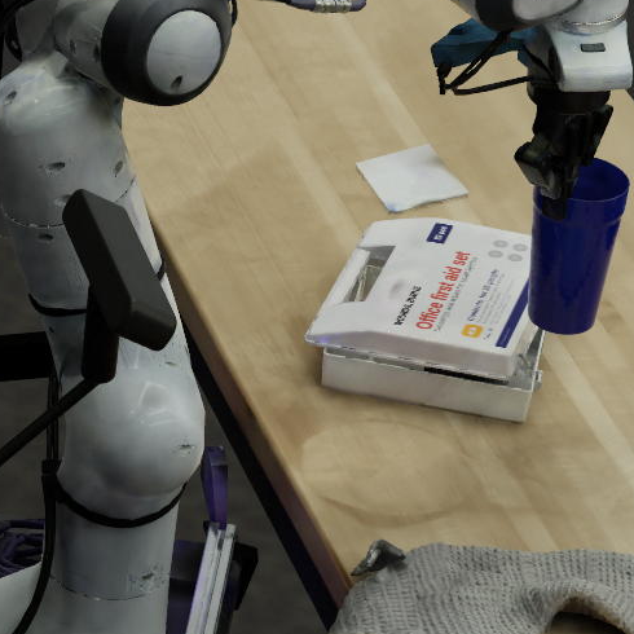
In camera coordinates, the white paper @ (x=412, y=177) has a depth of 13ft.
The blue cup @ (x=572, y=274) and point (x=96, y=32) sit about 2ft from each other.
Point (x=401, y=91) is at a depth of 13ft.
